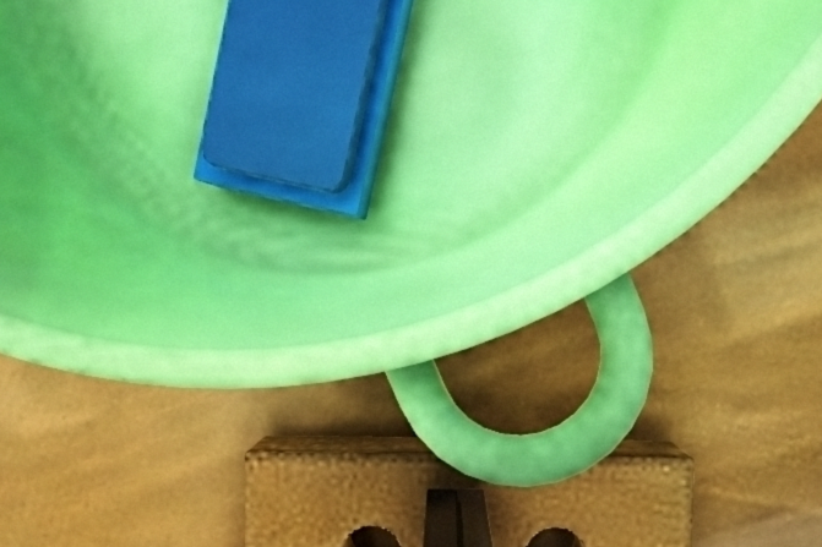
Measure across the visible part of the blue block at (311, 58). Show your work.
Physical size ≈ 3.2 cm
Endpoints: (220, 39), (396, 77)
Size in the image = √((396 - 220)² + (77 - 39)²) = 180 px
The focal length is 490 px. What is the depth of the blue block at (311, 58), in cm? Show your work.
Distance = focal length · physical size / size in the image = 490 · 3.2 / 180 = 8.7 cm
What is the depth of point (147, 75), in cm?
10.1
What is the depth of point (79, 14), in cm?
10.1
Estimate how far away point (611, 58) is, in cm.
9.8
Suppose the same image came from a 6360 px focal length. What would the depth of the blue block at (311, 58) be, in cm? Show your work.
Distance = focal length · physical size / size in the image = 6360 · 3.2 / 180 = 113.1 cm
